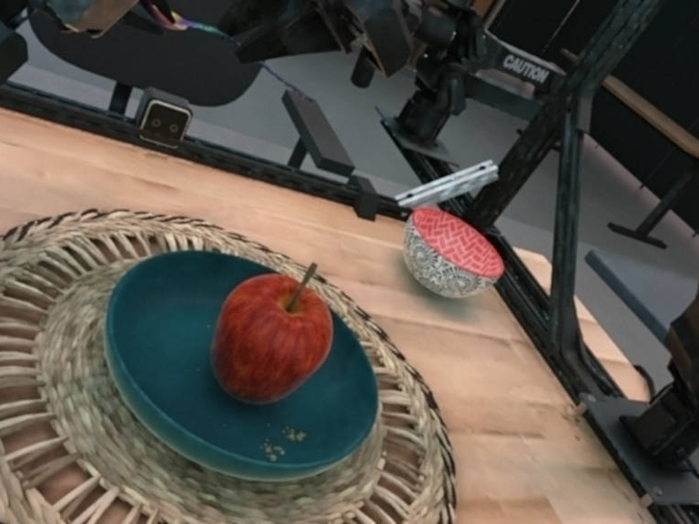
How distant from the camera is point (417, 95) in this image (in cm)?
104.7

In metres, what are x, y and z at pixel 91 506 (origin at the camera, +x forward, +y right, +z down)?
(0.351, -0.134, 0.127)

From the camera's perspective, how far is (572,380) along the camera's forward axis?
713 millimetres

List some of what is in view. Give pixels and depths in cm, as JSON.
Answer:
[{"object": "red apple", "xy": [262, 346], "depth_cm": 40.7}, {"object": "shiny iridescent spoon", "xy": [157, 15], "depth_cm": 42.4}, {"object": "round woven placemat", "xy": [86, 401], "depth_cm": 40.2}]

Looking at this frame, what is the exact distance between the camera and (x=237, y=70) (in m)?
1.39

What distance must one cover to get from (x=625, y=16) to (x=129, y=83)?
3.083 feet

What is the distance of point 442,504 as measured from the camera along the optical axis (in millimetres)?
479

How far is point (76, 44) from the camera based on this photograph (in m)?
1.25

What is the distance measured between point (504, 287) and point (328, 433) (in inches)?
16.47

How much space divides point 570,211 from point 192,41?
879 millimetres

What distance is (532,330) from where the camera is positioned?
779 mm

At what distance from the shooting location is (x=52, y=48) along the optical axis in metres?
1.24

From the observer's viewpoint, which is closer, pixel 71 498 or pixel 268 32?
pixel 71 498

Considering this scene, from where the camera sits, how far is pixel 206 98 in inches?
54.89

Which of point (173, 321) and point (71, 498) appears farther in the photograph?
point (173, 321)

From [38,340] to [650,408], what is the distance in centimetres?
53.4

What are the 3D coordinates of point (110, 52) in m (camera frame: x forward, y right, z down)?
(1.277, -0.451, -0.397)

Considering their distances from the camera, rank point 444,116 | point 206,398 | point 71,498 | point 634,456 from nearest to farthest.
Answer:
point 71,498, point 206,398, point 634,456, point 444,116
